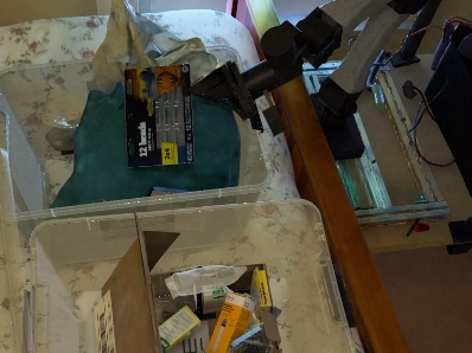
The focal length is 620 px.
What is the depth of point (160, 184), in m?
1.26
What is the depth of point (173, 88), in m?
1.20
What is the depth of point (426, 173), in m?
1.52
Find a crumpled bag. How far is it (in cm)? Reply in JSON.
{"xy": [122, 20], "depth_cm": 130.2}
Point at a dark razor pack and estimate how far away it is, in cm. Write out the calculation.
Position in the image: (157, 113)
Edges: (156, 66), (161, 165)
Span in the image = √((161 - 156)² + (165 - 66)²) = 99 px
Actual span ≈ 19.9 cm
Depth = focal length × actual span / span in the image = 620 × 19.9 / 99 = 124.6 cm
